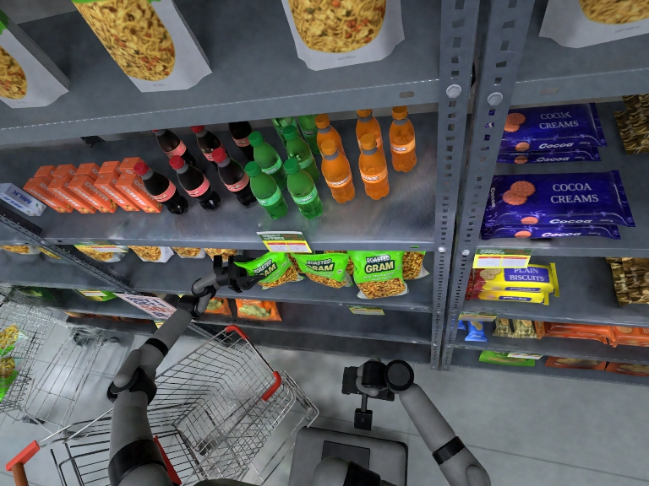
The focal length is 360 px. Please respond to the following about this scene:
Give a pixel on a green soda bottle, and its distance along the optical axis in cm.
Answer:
(302, 180), 72.9 cm

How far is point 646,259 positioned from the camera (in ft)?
2.97

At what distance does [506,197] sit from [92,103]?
731 mm

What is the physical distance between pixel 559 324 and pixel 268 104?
1.21 metres

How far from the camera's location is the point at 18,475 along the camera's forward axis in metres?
1.03

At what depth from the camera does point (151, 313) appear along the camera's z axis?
162.9cm

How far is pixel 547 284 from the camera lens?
91.4cm

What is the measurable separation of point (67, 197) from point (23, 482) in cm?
82.0

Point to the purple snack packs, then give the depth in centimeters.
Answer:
(540, 199), 65.0 centimeters

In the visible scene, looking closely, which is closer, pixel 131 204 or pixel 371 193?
pixel 371 193

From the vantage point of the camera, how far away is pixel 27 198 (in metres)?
1.09

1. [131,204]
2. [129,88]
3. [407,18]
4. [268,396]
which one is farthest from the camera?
[268,396]

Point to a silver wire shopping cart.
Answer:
[170,467]

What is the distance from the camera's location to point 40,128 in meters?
0.60

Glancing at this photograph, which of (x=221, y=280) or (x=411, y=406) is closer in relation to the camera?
(x=411, y=406)

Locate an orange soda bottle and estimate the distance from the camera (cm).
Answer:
(379, 181), 75.4 cm

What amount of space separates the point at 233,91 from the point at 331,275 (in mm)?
619

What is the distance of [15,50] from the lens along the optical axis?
554 millimetres

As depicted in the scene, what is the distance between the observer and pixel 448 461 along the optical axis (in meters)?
0.67

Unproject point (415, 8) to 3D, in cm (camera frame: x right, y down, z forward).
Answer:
(12.4, -32.0, 49.1)

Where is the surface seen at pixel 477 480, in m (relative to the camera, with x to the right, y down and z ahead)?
(0.269, 0.417, 0.632)

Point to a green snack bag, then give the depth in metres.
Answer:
(278,276), 1.074 metres
